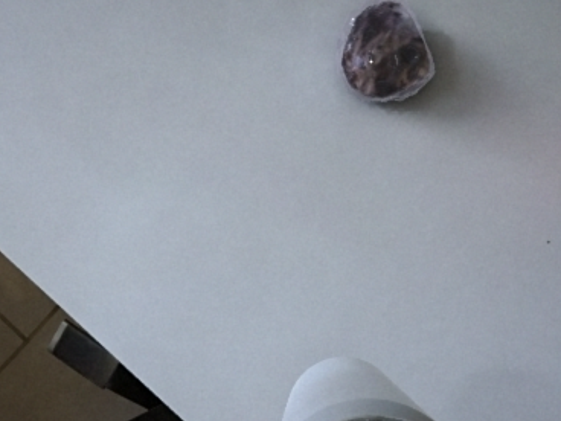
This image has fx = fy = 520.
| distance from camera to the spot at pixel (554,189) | 15.2 inches |
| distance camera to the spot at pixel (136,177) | 16.5 inches |
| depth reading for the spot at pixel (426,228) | 15.3 inches |
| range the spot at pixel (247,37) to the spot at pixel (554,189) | 10.4 inches |
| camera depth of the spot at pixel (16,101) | 17.3 inches |
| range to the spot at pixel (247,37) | 17.1 inches |
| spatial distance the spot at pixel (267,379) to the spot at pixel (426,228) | 6.5 inches |
